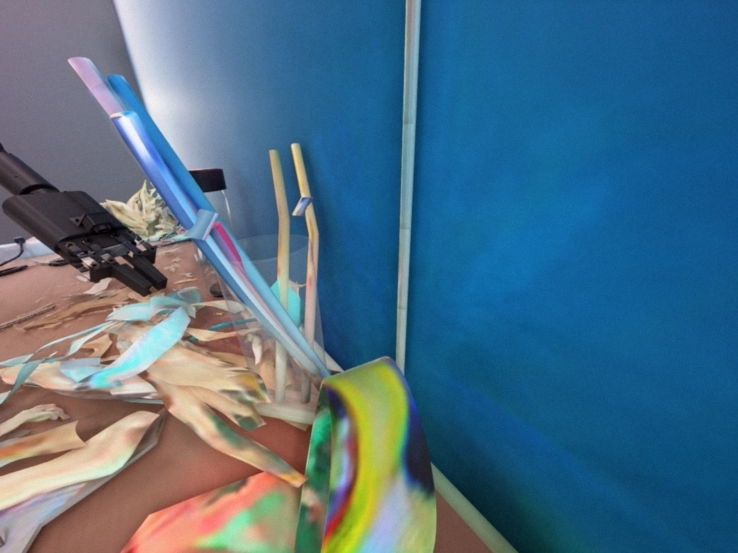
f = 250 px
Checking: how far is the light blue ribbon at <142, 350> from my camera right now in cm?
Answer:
20.7 cm.
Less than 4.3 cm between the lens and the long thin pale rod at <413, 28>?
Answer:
No.
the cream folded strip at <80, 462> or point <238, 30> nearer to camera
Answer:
The cream folded strip at <80, 462>.
